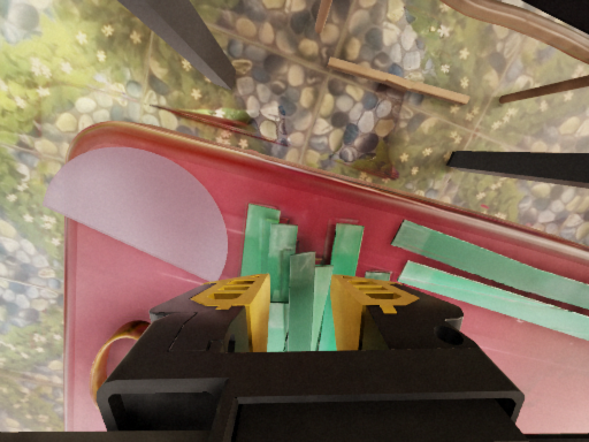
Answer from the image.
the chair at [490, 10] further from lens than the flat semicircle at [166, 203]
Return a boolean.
True
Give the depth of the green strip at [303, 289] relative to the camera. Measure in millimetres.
About 134 millimetres.
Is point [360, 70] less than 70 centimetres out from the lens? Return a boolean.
True
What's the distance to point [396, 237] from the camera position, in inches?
Somewhere near 5.4 inches.
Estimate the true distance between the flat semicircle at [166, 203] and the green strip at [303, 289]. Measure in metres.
My estimate is 0.090 metres.
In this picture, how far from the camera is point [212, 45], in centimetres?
Point [212, 45] sits about 36.9 centimetres away.
